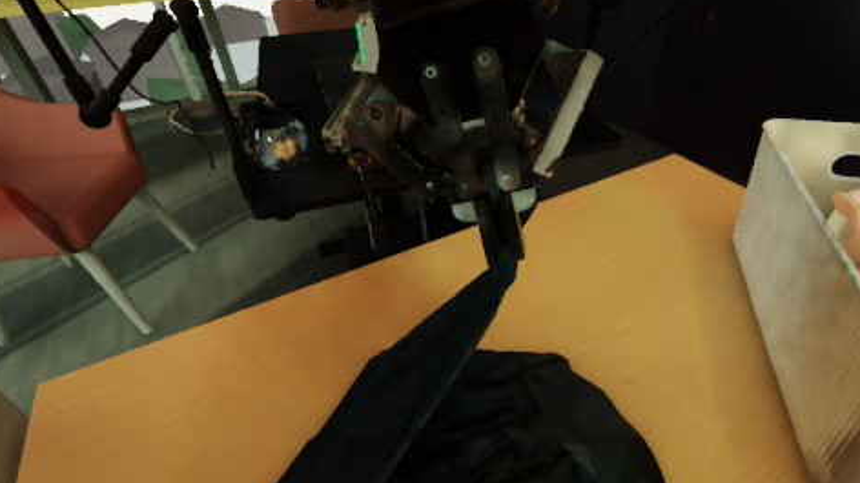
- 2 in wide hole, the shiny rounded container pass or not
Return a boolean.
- false
